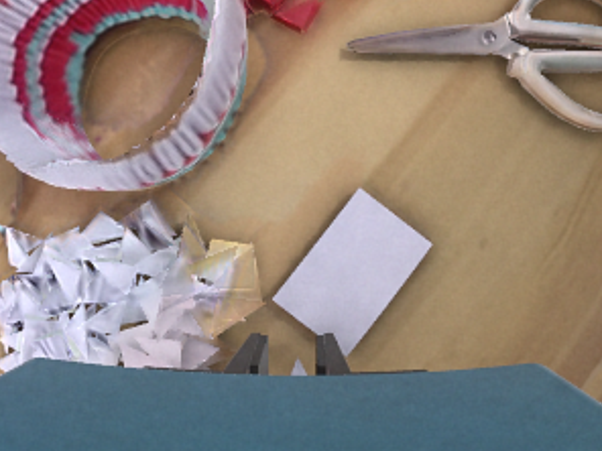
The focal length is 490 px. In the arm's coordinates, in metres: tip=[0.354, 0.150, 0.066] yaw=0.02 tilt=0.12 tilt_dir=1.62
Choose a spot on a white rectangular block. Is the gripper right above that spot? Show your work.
White rectangular block: pixel (363, 267)
Going straight down, the gripper lands at: (294, 351)
Error right in the picture ≈ 0.030 m
Error up in the picture ≈ 0.038 m
Picture right, in the arm's axes = (cos(yaw), sin(yaw)) = (cos(0.02), sin(0.02)) = (1.000, 0.020)
Picture up, in the arm's axes = (-sin(yaw), cos(yaw)) = (-0.020, 1.000)
Move = error right × picture right + error up × picture up = 0.030 × (1.000, 0.020) + 0.038 × (-0.020, 1.000) = (0.029, 0.039) m
Target = tip + move = (0.354, 0.150) + (0.029, 0.039) = (0.383, 0.189) m
Length of the move = √(0.029² + 0.039²) = 0.049 m
Lined up (within 0.02 m)? 0.049 ≥ 0.02, so no
